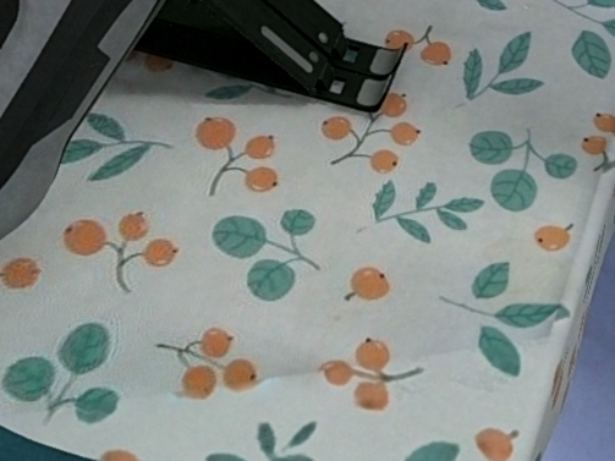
**Question:** Can you tell how far the black folding stand at (275, 20) is from the camera?
**Answer:** 96.4 cm.

**Question:** Can you tell how far the spot at pixel (239, 286) is from the camera?
**Answer:** 87.8 cm.

**Question:** Can you tell how far the spot at pixel (273, 169) is from the camera?
**Answer:** 93.8 cm.

**Question:** Can you tell how far the spot at pixel (80, 185) is from the camera?
**Answer:** 92.4 cm.

**Question:** Can you tell how far the spot at pixel (177, 457) is from the camera?
**Answer:** 80.2 cm.

**Question:** Can you tell how far the spot at pixel (124, 241) is from the camera?
**Answer:** 89.7 cm.

**Question:** For this image, is the spot at pixel (329, 369) less than 190 cm away from the camera? Answer yes or no.
**Answer:** Yes.

